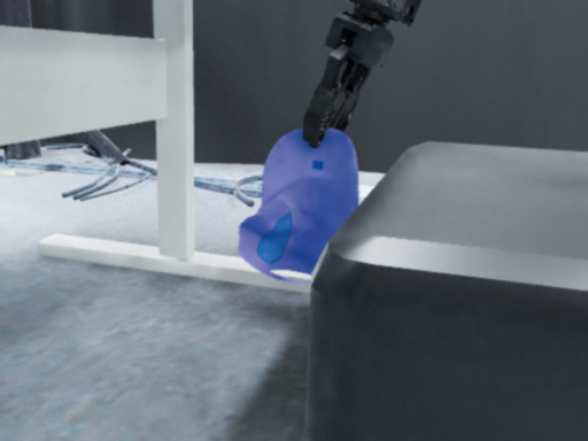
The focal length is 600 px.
Estimate, in the real 3D scene, the distance from the spot at (331, 361) to the spot at (329, 155). Reply in plain English.
Straight-line distance, the spot at (331, 361) to the spot at (329, 155): 46.9 centimetres.

Of the spot at (400, 68) and the spot at (331, 361), which lies nearer to the camera? Use a full sentence.
Between the spot at (400, 68) and the spot at (331, 361), the one that comes first in depth is the spot at (331, 361).

Which would the camera see as farther away: the spot at (329, 155) or the spot at (222, 261)? Use a full sentence.
Of the spot at (329, 155) and the spot at (222, 261), the more distant from the viewpoint is the spot at (222, 261).

closer to camera: the spot at (434, 279) or the spot at (288, 172)? Use a full sentence.
Looking at the spot at (434, 279) and the spot at (288, 172), what sits nearer the lens is the spot at (434, 279).

